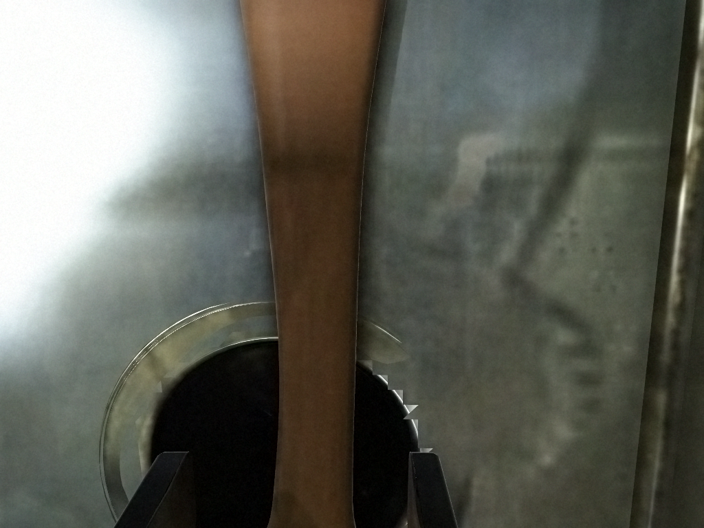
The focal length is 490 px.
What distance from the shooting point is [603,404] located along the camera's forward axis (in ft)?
0.478

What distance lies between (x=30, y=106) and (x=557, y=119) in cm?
14.2

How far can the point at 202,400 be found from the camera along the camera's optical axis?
0.552ft

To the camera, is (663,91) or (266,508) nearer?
(663,91)

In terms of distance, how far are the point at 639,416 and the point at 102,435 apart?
0.539ft

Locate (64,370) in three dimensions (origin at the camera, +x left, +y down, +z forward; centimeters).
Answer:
(8.8, 3.3, 15.1)

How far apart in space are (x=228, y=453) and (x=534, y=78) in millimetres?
156

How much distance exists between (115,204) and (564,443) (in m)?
0.150

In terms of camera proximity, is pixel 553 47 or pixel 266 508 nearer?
pixel 553 47

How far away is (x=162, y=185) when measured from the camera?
13.8cm

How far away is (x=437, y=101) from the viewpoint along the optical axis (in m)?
0.132

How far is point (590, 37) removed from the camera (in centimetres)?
12.6

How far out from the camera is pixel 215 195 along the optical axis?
13.9cm

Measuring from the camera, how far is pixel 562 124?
13.1cm

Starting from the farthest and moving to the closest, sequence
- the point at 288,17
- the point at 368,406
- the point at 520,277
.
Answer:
the point at 368,406, the point at 520,277, the point at 288,17

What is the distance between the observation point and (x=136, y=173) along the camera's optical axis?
0.137m

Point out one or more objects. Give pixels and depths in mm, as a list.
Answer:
- wooden spatula (295, 42): 120 mm

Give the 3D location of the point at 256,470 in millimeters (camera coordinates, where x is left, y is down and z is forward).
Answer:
(35, 76, 180)
